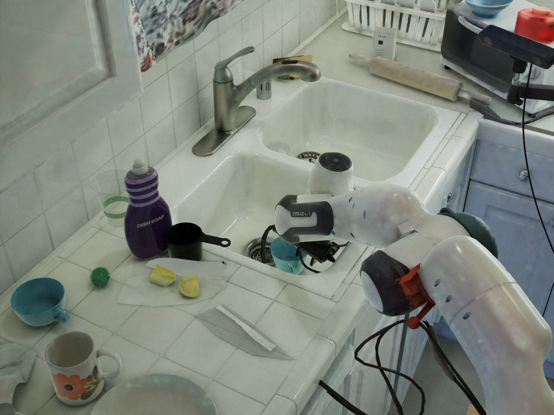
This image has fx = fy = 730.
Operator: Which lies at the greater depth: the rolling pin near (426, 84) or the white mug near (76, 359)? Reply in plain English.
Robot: The rolling pin is more distant.
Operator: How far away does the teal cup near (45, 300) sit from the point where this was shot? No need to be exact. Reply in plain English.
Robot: Estimated at 1.4m.
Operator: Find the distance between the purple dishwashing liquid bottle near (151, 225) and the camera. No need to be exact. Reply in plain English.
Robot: Maybe 1.5m.
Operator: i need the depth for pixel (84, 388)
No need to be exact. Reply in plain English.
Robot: It's roughly 1.2m from the lens.
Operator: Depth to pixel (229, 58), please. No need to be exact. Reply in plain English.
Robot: Its depth is about 1.8m.
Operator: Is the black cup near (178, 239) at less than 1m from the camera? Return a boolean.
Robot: False
